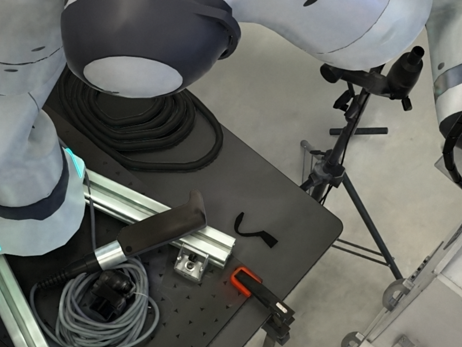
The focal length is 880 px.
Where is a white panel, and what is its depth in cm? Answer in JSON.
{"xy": [457, 237], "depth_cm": 118.6}
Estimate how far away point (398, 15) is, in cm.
65.2
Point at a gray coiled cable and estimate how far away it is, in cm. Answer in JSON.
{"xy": [69, 295], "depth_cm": 118.6}
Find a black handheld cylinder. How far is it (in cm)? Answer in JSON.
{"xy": [141, 231], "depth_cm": 119.8}
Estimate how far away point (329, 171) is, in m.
1.629
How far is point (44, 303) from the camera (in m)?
1.217
